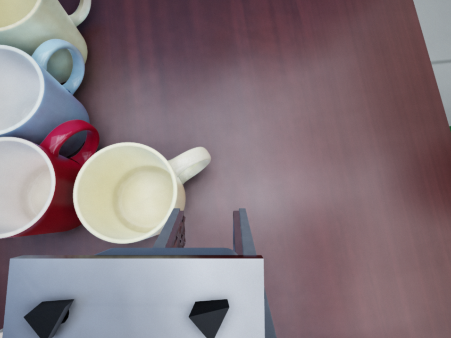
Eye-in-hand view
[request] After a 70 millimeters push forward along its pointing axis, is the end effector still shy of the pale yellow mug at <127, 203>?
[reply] yep
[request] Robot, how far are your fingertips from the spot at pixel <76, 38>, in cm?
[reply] approx. 28.7 centimeters
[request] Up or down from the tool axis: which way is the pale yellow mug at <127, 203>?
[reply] down
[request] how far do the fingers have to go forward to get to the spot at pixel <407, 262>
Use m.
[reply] approx. 0.148 meters
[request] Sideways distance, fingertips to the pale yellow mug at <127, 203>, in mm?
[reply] left by 102 millimeters
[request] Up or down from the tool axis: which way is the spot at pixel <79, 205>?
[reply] down
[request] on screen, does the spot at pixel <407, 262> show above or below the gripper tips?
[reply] below
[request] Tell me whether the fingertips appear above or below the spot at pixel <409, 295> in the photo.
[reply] above
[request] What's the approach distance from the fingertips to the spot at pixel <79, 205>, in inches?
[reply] approx. 2.7 inches
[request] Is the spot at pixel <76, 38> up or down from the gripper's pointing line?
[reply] up
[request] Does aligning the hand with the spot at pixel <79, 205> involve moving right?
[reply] nope
